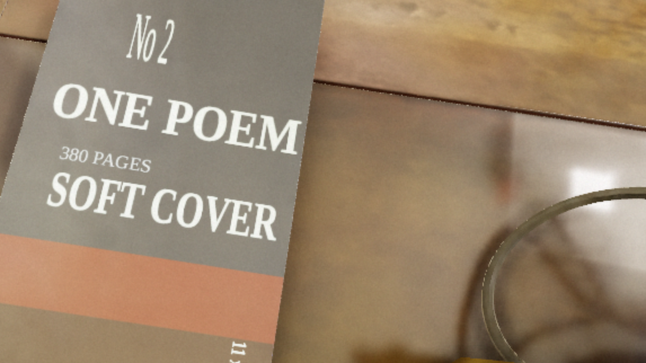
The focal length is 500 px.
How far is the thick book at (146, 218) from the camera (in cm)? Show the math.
Real size ≈ 10.8 cm
Endpoints: (0, 196), (289, 240)
Apparent size = √((289 - 0)² + (240 - 196)²) = 292 px
Depth = focal length · real size / apparent size = 500 · 10.8 / 292 = 18.5 cm
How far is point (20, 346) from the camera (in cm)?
17.0
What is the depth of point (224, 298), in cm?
17.9
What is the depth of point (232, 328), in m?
0.176
